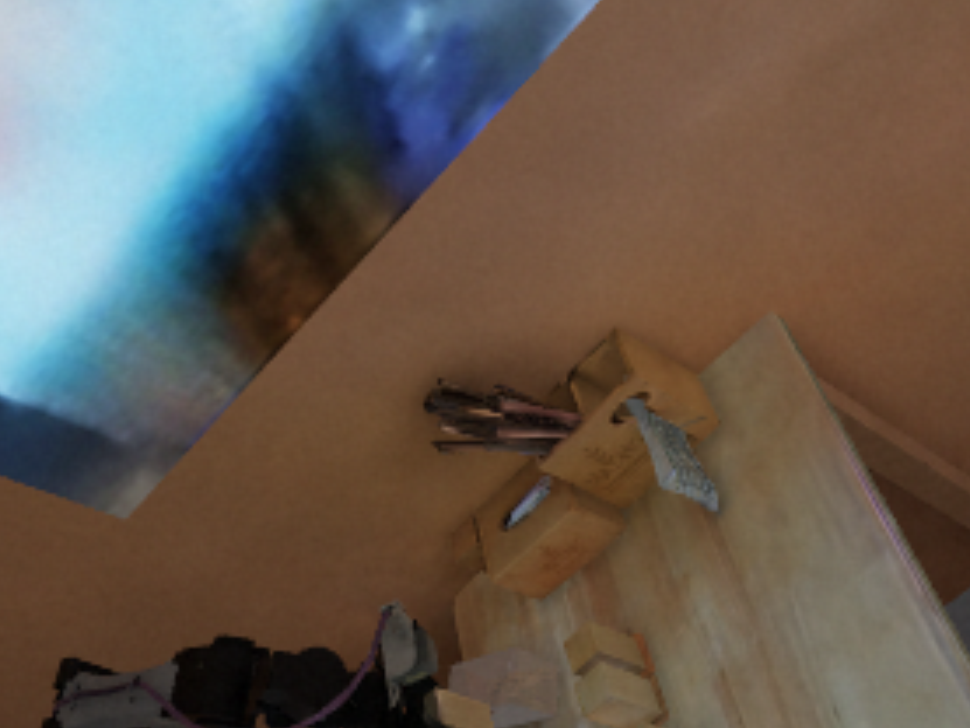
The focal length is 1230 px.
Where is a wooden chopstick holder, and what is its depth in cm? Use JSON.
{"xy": [611, 470], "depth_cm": 144.2}
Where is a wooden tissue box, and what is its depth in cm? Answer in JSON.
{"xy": [534, 537], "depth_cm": 145.9}
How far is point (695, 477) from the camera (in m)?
1.36
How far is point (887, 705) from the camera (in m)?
1.12
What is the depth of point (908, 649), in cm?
113.4
